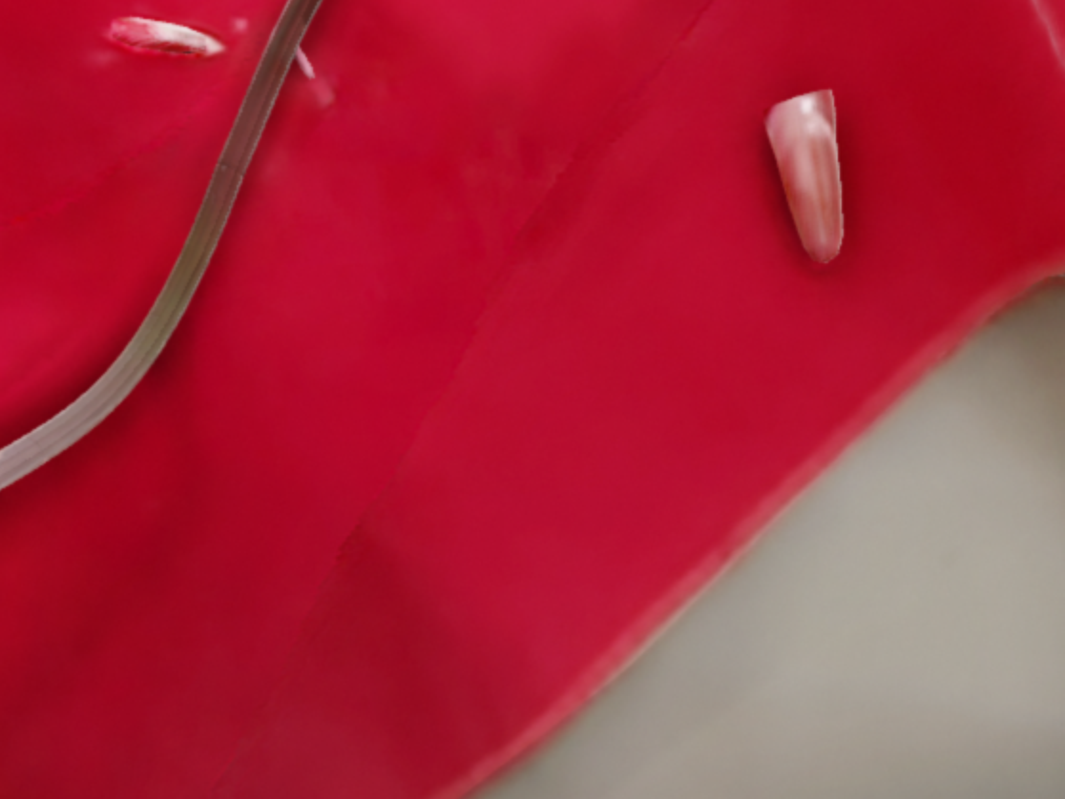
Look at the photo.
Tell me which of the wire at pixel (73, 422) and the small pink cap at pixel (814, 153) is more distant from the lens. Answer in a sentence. Of the wire at pixel (73, 422) and the small pink cap at pixel (814, 153), the one with the larger depth is the small pink cap.
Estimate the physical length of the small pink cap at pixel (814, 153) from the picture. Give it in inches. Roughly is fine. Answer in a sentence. In real life, the small pink cap at pixel (814, 153) is about 1 inch long.
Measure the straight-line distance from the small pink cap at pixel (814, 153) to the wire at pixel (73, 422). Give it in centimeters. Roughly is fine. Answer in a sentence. The vector from the small pink cap at pixel (814, 153) to the wire at pixel (73, 422) has a length of 13 centimeters.
